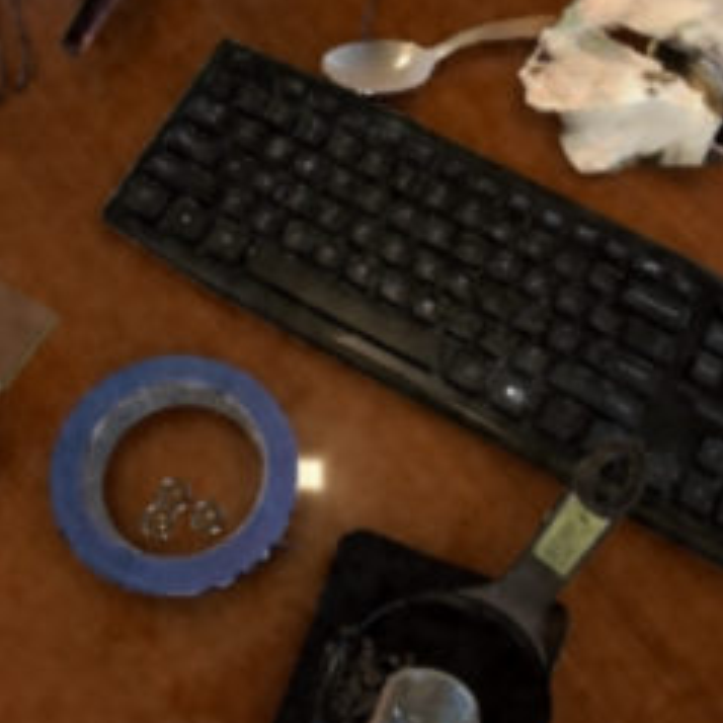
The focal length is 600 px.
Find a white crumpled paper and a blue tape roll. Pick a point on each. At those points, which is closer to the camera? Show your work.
White crumpled paper: pixel (639, 123), depth: about 33.3 cm
Blue tape roll: pixel (183, 572), depth: about 24.9 cm
Compare the depths: 24.9 < 33.3
Answer: blue tape roll
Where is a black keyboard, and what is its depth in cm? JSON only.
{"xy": [323, 183], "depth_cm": 31.6}
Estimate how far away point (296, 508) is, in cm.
28.6
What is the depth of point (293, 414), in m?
0.299
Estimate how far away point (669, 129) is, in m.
0.331
